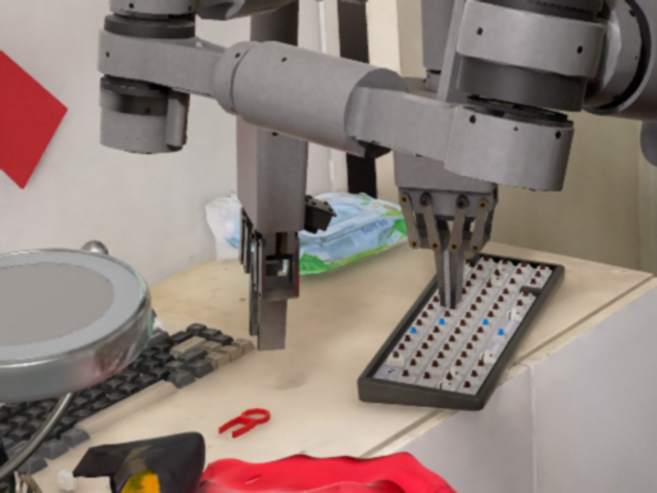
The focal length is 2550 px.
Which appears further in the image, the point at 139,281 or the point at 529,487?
the point at 529,487

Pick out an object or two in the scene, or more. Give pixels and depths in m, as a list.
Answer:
- partly assembled keyboard (433, 351): 2.313 m
- red switch puller (244, 429): 2.203 m
- round mirror lamp (53, 317): 1.763 m
- beige space bar keycap (96, 421): 2.224 m

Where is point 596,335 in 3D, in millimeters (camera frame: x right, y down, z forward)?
(252, 84, 2404)

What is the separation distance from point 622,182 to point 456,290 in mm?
895

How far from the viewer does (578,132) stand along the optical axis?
310.5 centimetres

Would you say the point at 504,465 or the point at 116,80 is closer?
the point at 116,80

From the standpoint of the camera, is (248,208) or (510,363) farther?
(510,363)

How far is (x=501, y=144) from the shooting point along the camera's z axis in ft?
5.020

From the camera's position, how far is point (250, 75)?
5.572 feet

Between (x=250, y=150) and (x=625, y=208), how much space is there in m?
1.202

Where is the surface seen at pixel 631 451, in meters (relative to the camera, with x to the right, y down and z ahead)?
(0.298, 0.201, 2.502)

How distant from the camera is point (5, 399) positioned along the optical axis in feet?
5.636

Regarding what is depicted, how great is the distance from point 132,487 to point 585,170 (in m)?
1.513

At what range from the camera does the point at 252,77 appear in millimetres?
1697

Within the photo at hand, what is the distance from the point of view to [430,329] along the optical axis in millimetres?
2361

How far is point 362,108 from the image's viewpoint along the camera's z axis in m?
1.635

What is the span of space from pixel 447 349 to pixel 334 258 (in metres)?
0.288

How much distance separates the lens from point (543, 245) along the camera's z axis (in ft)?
10.091
